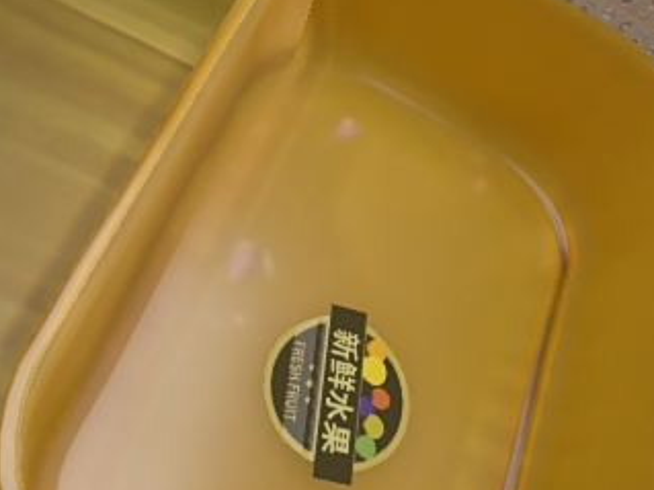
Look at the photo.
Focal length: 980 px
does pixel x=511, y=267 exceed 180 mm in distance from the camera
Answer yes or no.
Yes

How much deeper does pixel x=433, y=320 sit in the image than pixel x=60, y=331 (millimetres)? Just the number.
108

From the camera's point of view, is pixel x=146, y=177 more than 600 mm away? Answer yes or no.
No

